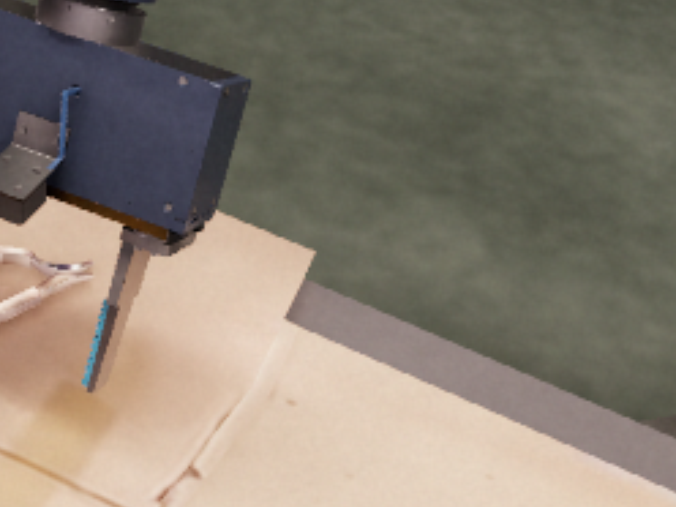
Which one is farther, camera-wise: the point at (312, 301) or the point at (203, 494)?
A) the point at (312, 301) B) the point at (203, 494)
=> A
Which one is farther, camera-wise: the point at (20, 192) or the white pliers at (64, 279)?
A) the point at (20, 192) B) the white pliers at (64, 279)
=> B
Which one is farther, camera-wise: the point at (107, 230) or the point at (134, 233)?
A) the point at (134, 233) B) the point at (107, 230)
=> B
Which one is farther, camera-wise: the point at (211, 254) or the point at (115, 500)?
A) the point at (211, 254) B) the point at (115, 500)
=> A
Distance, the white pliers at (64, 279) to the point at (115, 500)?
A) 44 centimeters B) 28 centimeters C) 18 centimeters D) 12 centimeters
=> C
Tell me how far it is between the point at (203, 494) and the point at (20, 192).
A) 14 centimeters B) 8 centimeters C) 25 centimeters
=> C
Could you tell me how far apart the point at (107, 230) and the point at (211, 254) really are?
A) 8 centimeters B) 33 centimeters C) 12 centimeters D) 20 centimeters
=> A
